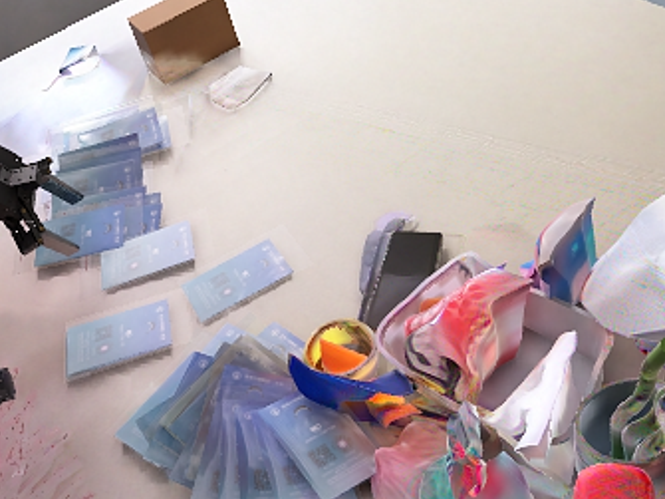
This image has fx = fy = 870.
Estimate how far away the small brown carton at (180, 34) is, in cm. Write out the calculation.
Physical size ~ 17.5 cm
Edges: (141, 54), (228, 10)
Apparent size = sqrt((228 - 141)**2 + (54 - 10)**2) = 97 px
Distance from the camera = focal length * physical size / apparent size = 870 * 17.5 / 97 = 157.0 cm
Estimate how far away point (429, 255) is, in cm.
109.7
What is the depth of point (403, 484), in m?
0.856
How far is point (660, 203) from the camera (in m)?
0.928
